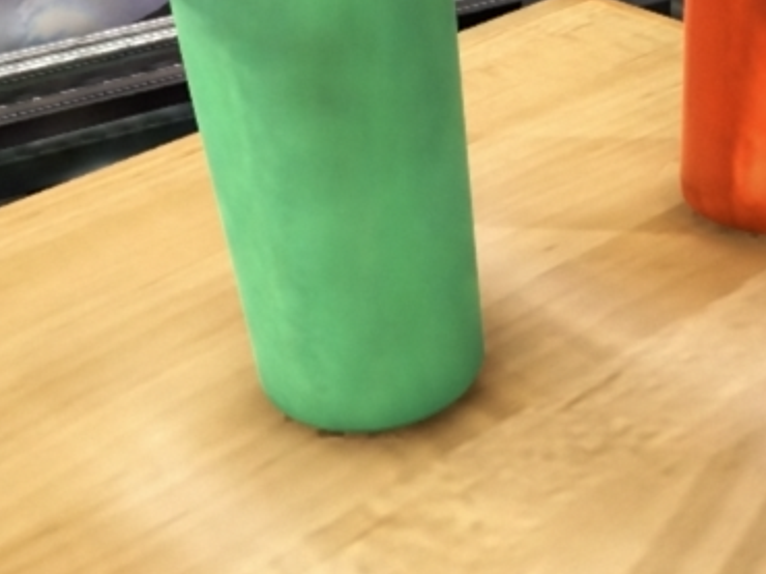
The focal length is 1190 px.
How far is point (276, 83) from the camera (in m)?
0.151
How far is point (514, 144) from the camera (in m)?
0.257
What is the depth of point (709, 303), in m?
0.202
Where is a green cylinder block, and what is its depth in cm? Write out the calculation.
Location: (309, 81)
Opposite edges: (211, 178), (465, 127)
Apparent span = sqrt((465 - 211)^2 + (178 - 127)^2) = 259 px
Physical span: about 3.6 cm
Distance from the camera = focal length * physical span / apparent span = 1190 * 3.6 / 259 = 16.5 cm
